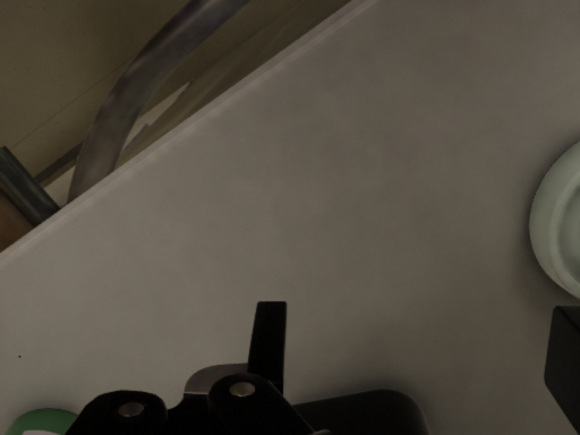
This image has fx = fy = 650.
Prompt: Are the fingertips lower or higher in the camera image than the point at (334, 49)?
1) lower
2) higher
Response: 1

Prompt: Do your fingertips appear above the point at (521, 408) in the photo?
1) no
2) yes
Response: 2

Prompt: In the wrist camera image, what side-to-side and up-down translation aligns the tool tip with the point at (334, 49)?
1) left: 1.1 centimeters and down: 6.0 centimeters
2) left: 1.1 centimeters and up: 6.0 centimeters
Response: 2

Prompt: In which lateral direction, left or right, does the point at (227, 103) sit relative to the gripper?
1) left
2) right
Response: 1

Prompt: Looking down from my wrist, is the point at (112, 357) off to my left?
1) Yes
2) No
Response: 1

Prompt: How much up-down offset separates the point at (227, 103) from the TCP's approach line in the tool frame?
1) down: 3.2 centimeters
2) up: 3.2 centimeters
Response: 2

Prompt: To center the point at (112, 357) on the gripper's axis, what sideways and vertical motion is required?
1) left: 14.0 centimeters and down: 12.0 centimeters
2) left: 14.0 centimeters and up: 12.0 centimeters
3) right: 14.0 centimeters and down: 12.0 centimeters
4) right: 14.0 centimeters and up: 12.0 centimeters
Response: 1

